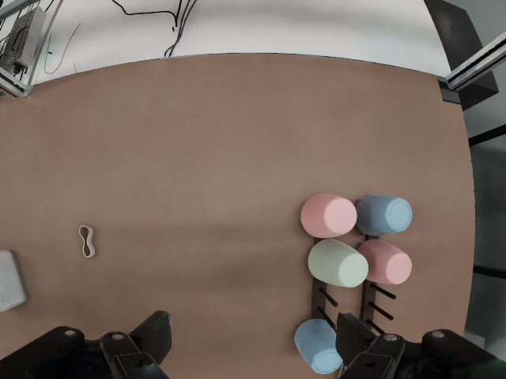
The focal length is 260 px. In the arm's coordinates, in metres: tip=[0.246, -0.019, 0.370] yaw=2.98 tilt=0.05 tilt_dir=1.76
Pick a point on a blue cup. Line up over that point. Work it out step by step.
Blue cup: at (380, 217)
Going straight down, the gripper lands at: (250, 248)
Offset right in the image ~ 0.207 m
Offset up in the image ~ 0.055 m
Image right, in the arm's axes = (cos(yaw), sin(yaw)) = (cos(2.98), sin(2.98)) = (-0.987, 0.161)
Image up, in the arm's axes = (-sin(yaw), cos(yaw)) = (-0.161, -0.987)
Move = offset right * image right + offset up * image up = 0.207 * (-0.987, 0.161) + 0.055 * (-0.161, -0.987) = (-0.213, -0.021) m
Target = tip + move = (0.246, -0.019) + (-0.213, -0.021) = (0.033, -0.040) m
Distance to move = sqrt((-0.213)**2 + (-0.021)**2) = 0.214 m
Lined up already (within 0.02 m)? 0.214 >= 0.02, so no
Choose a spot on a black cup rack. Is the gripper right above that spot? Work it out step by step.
Black cup rack: at (369, 313)
Going straight down, the gripper lands at: (250, 248)
Offset right in the image ~ 0.241 m
Offset up in the image ~ -0.144 m
Image right, in the arm's axes = (cos(yaw), sin(yaw)) = (cos(2.98), sin(2.98)) = (-0.987, 0.161)
Image up, in the arm's axes = (-sin(yaw), cos(yaw)) = (-0.161, -0.987)
Move = offset right * image right + offset up * image up = 0.241 * (-0.987, 0.161) + (-0.144) * (-0.161, -0.987) = (-0.215, 0.181) m
Target = tip + move = (0.246, -0.019) + (-0.215, 0.181) = (0.031, 0.162) m
Distance to move = sqrt((-0.215)**2 + 0.181**2) = 0.281 m
Lined up (within 0.02 m)? 0.281 >= 0.02, so no
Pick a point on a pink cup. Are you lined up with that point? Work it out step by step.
Pink cup: at (338, 218)
Going straight down, the gripper lands at: (250, 248)
Offset right in the image ~ 0.129 m
Offset up in the image ~ 0.056 m
Image right, in the arm's axes = (cos(yaw), sin(yaw)) = (cos(2.98), sin(2.98)) = (-0.987, 0.161)
Image up, in the arm's axes = (-sin(yaw), cos(yaw)) = (-0.161, -0.987)
Move = offset right * image right + offset up * image up = 0.129 * (-0.987, 0.161) + 0.056 * (-0.161, -0.987) = (-0.136, -0.035) m
Target = tip + move = (0.246, -0.019) + (-0.136, -0.035) = (0.110, -0.054) m
Distance to move = sqrt((-0.136)**2 + (-0.035)**2) = 0.140 m
Lined up (within 0.02 m)? 0.140 >= 0.02, so no
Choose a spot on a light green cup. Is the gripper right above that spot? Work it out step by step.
Light green cup: at (329, 269)
Going straight down, the gripper lands at: (250, 248)
Offset right in the image ~ 0.122 m
Offset up in the image ~ -0.025 m
Image right, in the arm's axes = (cos(yaw), sin(yaw)) = (cos(2.98), sin(2.98)) = (-0.987, 0.161)
Image up, in the arm's axes = (-sin(yaw), cos(yaw)) = (-0.161, -0.987)
Move = offset right * image right + offset up * image up = 0.122 * (-0.987, 0.161) + (-0.025) * (-0.161, -0.987) = (-0.116, 0.044) m
Target = tip + move = (0.246, -0.019) + (-0.116, 0.044) = (0.130, 0.025) m
Distance to move = sqrt((-0.116)**2 + 0.044**2) = 0.124 m
Lined up (within 0.02 m)? 0.124 >= 0.02, so no
